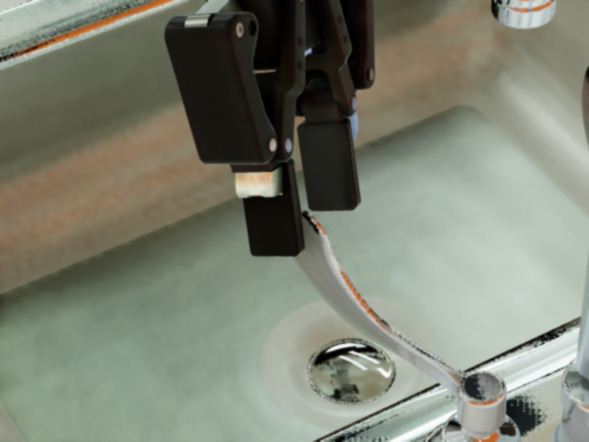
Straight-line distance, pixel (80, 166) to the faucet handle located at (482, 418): 392 mm.
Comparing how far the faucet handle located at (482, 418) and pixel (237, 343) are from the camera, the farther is pixel (237, 343).
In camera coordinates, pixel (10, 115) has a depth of 1023 mm.
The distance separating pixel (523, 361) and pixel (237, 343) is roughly 213 mm.
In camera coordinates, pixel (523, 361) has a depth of 834 mm.
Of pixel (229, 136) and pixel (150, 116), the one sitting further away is pixel (150, 116).
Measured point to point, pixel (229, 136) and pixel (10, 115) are 339 mm apart.
